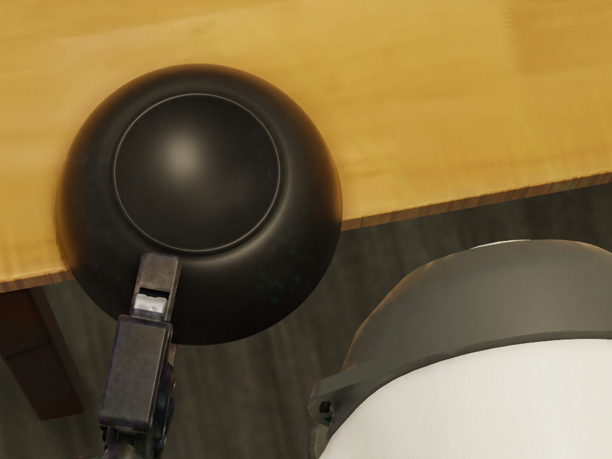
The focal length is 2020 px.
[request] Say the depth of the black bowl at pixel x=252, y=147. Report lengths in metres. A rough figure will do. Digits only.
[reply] 1.1
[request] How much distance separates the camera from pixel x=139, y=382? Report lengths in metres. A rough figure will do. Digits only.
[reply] 1.1
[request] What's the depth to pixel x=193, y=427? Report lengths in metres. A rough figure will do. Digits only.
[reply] 1.9
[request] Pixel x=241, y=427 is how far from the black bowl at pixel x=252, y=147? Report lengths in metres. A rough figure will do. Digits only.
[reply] 0.8
